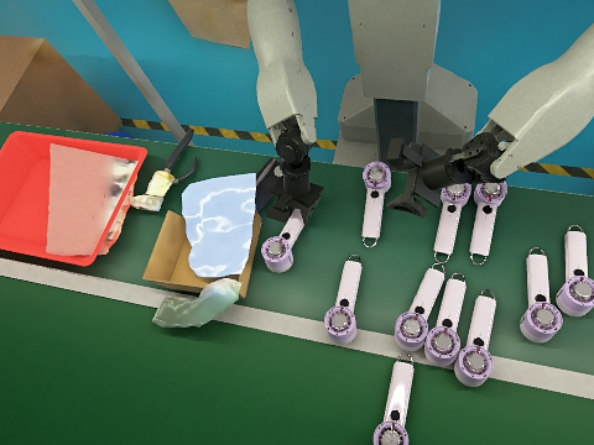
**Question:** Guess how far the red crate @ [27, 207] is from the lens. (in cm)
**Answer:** 126.9 cm or so.

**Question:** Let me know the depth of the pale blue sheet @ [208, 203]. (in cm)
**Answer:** Roughly 109.7 cm from the viewpoint.

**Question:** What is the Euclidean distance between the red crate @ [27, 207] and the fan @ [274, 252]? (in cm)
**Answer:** It comes to 74.8 cm.

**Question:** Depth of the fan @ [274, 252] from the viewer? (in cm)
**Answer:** Looks like 98.5 cm.

